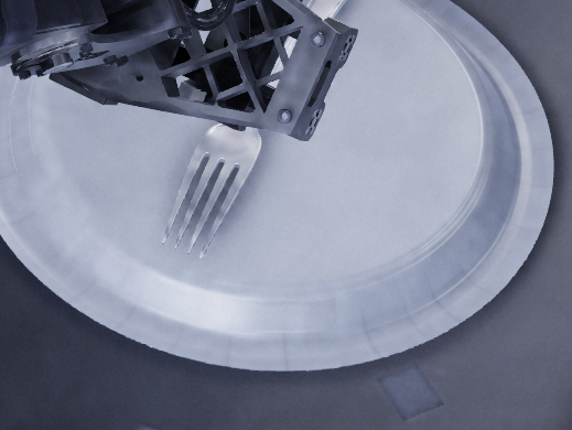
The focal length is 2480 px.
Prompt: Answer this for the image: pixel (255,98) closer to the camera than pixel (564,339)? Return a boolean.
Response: True

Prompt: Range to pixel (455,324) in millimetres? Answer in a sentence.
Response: Relative to the camera, pixel (455,324) sits at a depth of 1057 millimeters.

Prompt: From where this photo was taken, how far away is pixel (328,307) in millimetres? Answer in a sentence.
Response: The camera sees pixel (328,307) at a depth of 1046 millimeters.

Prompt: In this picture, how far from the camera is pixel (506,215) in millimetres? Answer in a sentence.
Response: From where the picture was taken, pixel (506,215) is about 1099 millimeters away.

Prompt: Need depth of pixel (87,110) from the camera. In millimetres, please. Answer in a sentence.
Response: The distance between the camera and pixel (87,110) comes out to 1095 millimeters.

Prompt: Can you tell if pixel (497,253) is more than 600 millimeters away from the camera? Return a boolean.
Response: True

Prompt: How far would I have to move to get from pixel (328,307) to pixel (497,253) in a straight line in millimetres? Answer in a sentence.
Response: A straight line from pixel (328,307) to pixel (497,253) would be 88 millimeters long.

